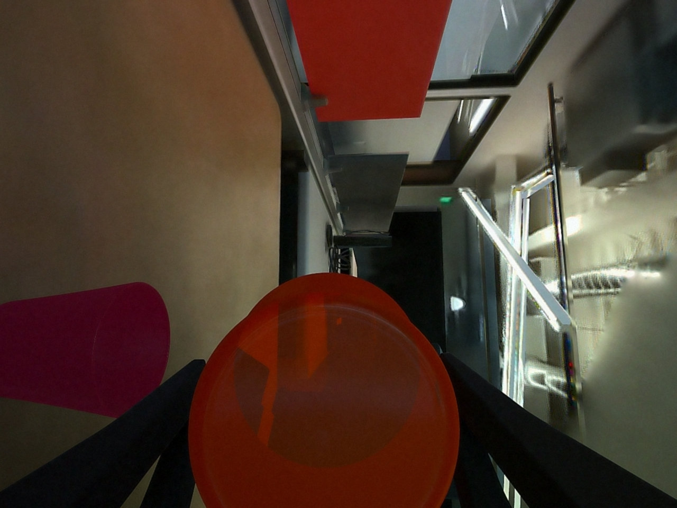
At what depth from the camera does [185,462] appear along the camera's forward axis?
92mm

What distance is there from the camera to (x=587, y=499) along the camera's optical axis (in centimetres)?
5.3

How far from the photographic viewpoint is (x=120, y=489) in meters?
0.07

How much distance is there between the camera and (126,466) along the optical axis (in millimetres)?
67

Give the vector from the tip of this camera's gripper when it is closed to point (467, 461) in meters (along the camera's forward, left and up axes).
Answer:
(-0.018, -0.035, -0.016)

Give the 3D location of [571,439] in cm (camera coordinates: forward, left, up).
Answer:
(6.7, -4.0, -3.1)

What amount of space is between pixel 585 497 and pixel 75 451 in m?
0.08

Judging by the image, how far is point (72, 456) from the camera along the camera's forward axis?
64 millimetres

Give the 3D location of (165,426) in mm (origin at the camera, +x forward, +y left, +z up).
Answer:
(82, 36, -36)

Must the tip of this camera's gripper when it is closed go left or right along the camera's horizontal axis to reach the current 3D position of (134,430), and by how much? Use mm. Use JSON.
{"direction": "left", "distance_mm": 33}

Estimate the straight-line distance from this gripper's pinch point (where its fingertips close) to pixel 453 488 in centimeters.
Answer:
12.6

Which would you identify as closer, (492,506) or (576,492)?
(576,492)

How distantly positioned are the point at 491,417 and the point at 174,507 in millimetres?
71

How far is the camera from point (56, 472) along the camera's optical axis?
0.06 metres

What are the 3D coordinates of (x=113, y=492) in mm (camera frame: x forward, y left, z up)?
(64, 36, -39)

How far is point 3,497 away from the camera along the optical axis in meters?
0.06

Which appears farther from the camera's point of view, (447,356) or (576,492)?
(447,356)

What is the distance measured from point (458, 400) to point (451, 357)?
1.2 centimetres

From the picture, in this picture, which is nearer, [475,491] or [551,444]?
[551,444]

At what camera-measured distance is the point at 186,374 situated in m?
0.10

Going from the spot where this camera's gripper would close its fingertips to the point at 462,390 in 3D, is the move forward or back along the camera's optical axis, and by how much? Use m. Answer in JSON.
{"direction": "back", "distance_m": 0.020}

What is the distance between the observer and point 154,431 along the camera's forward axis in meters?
0.08

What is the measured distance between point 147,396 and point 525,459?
75 millimetres
